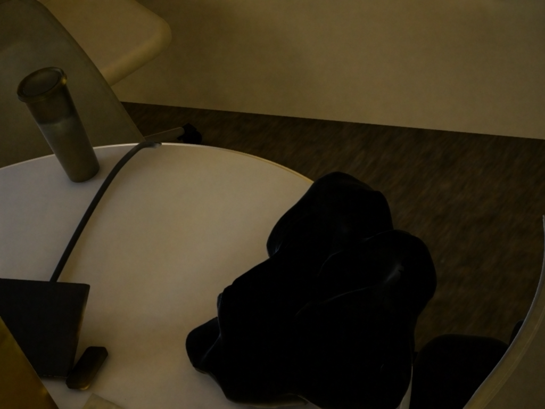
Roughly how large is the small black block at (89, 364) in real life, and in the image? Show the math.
True size ≈ 8.3 cm
Edges: (73, 389), (101, 346)
Size in the image = √((101 − 73)² + (389 − 346)²) = 51 px
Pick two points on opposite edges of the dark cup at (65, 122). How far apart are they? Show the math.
True size ≈ 21.8 cm
Edges: (33, 71), (97, 173)
Size in the image = √((97 − 33)² + (173 − 71)²) = 120 px
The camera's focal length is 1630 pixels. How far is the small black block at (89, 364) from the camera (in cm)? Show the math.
Distance from the camera = focal length × true size ÷ size in the image = 1630 × 8.3 ÷ 51 = 265.3 cm
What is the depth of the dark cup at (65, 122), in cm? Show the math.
Distance from the camera = focal length × true size ÷ size in the image = 1630 × 21.8 ÷ 120 = 296.1 cm
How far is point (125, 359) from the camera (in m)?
2.542
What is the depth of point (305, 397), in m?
2.289
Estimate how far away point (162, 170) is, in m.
2.903
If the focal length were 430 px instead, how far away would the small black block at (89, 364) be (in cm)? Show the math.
Distance from the camera = focal length × true size ÷ size in the image = 430 × 8.3 ÷ 51 = 70.0 cm
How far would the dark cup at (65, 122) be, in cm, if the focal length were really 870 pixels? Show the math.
Distance from the camera = focal length × true size ÷ size in the image = 870 × 21.8 ÷ 120 = 158.1 cm
